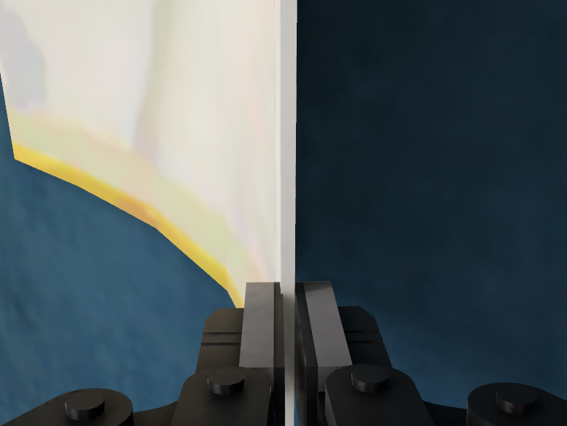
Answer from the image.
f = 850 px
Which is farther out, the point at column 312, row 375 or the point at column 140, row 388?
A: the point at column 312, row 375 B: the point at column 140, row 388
B: the point at column 140, row 388
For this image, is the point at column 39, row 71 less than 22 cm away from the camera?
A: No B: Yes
A: No
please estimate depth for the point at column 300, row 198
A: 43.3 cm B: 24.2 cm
B: 24.2 cm
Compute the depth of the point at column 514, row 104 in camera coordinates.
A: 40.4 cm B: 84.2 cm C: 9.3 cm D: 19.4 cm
D: 19.4 cm
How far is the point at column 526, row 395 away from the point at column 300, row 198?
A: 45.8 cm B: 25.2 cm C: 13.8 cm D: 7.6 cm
C: 13.8 cm
